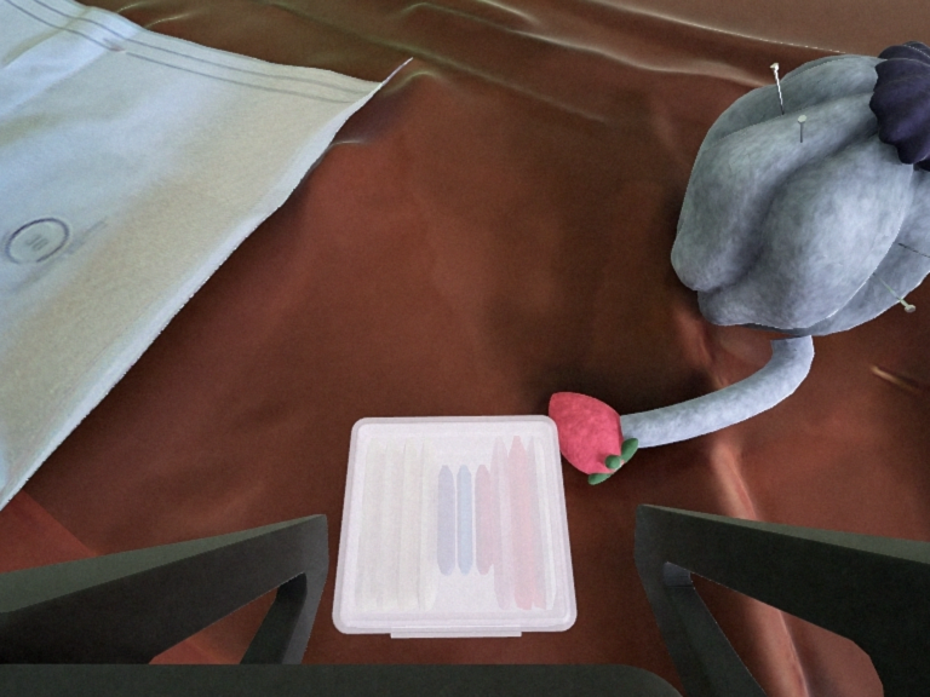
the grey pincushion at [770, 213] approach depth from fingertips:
3 centimetres
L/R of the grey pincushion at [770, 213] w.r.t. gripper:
right
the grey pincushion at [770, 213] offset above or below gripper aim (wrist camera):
8 centimetres up
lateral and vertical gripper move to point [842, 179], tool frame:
9 centimetres right, then 8 centimetres up
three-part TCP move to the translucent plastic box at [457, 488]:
1 centimetre left, 1 centimetre up, 1 centimetre forward
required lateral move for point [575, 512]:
right
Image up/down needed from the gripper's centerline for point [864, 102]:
up
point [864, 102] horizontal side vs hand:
right
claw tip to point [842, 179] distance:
12 centimetres
